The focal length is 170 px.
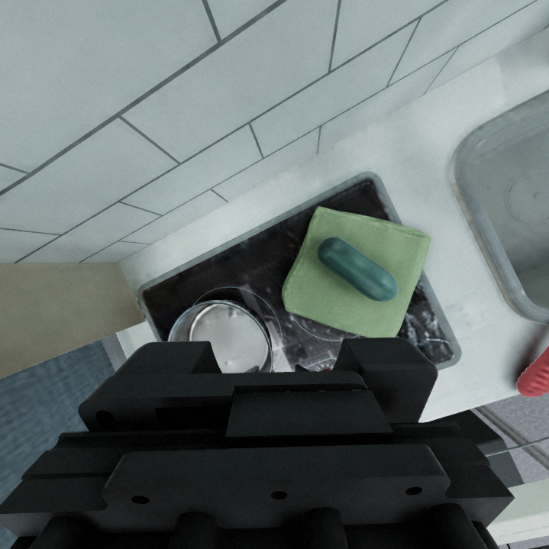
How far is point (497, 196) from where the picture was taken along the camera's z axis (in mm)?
195

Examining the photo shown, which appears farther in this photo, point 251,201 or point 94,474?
point 251,201

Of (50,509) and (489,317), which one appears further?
(489,317)

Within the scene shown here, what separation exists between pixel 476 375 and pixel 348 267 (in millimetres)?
164

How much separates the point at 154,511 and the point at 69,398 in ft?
1.02

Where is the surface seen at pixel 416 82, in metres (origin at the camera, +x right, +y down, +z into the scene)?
(0.109, -0.148, 0.125)

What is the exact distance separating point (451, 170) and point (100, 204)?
10.64 inches

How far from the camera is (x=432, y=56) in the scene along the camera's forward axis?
4.25 inches

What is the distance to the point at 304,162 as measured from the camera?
16.4 centimetres

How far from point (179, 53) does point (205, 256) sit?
0.461 feet

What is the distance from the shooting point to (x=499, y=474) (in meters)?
0.43

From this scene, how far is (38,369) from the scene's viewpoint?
204 millimetres

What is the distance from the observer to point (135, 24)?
0.167 feet

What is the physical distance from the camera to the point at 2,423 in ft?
0.57

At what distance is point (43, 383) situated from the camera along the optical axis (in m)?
0.20

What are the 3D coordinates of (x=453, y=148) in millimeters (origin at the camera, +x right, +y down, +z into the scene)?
(158, -112, 144)

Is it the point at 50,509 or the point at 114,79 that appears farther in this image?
the point at 114,79

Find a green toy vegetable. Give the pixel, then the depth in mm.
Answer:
(365, 272), 129 mm
